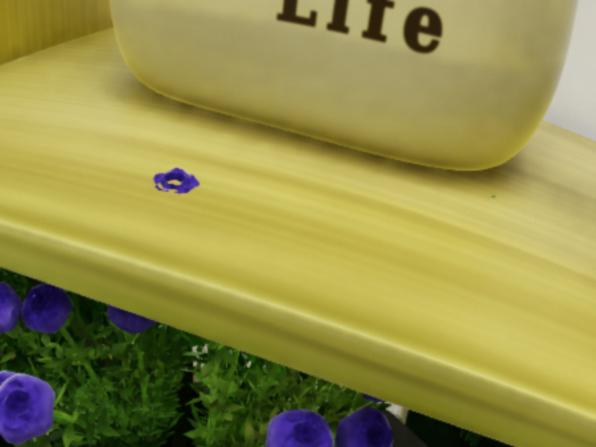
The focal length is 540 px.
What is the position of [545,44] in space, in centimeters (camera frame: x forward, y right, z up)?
(9.4, 4.7, 3.5)

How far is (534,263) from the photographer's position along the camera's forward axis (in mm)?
86

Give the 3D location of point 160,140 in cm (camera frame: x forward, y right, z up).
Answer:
(10.1, -2.6, 1.6)

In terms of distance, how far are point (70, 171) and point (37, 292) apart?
2.1 cm

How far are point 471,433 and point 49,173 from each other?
0.174m

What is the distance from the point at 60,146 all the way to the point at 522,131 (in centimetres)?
9.0

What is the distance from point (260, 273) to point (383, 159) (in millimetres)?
51

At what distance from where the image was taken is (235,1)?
0.097 metres

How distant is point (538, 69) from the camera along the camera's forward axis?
9.6cm

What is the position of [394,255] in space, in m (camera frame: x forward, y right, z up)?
(0.078, 0.014, -0.004)

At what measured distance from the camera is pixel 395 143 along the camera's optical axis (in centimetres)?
10.4

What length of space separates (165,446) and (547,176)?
0.135 metres

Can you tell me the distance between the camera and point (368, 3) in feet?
0.294

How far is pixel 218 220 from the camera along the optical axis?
0.257 ft

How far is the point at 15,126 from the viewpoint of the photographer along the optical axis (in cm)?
10.1

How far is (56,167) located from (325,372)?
0.187 ft

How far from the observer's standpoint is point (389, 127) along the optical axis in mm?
102

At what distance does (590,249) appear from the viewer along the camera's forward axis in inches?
3.79
